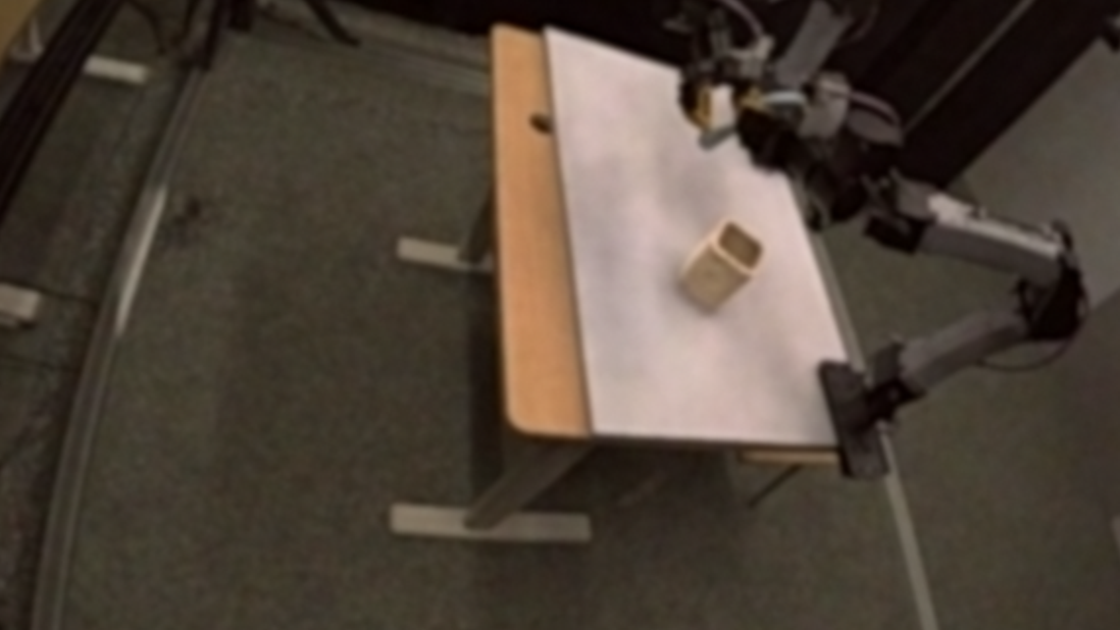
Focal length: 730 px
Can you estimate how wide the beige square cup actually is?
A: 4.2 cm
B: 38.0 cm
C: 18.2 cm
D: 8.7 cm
D

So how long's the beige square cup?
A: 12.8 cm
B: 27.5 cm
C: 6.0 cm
A

